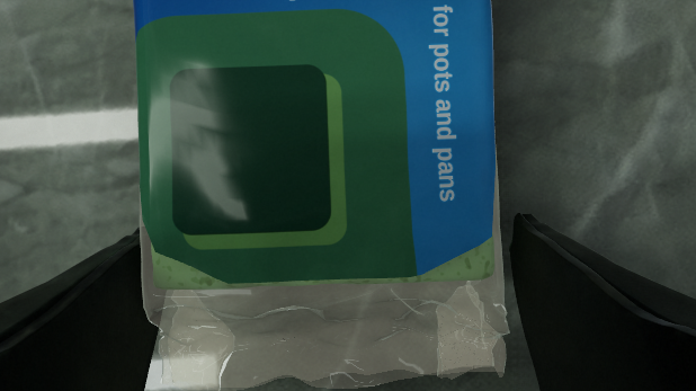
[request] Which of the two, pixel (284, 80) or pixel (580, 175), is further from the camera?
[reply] Pixel (580, 175).
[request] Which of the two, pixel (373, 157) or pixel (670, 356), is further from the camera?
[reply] Pixel (373, 157).
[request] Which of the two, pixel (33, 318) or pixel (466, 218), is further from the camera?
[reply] Pixel (466, 218).
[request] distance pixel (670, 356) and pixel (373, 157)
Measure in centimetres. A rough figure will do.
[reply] Around 7 centimeters.
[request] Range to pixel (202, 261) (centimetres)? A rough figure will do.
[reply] Around 12 centimeters.
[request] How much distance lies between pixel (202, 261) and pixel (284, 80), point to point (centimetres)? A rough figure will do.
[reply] Around 4 centimeters.
